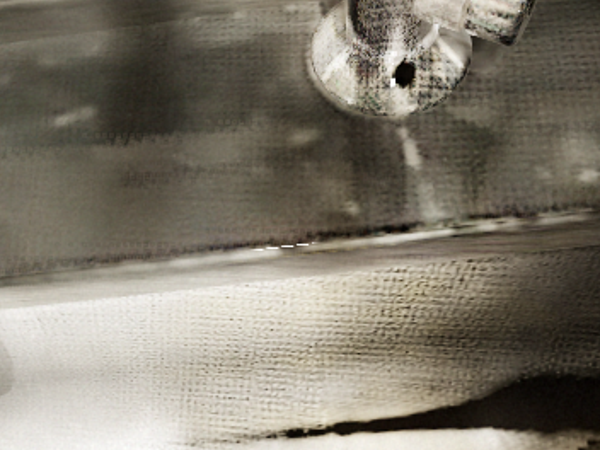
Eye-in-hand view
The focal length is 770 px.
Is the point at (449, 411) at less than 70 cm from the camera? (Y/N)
Y
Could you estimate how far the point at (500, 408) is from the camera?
31.6 cm
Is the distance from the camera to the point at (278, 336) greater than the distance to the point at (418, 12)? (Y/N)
Y
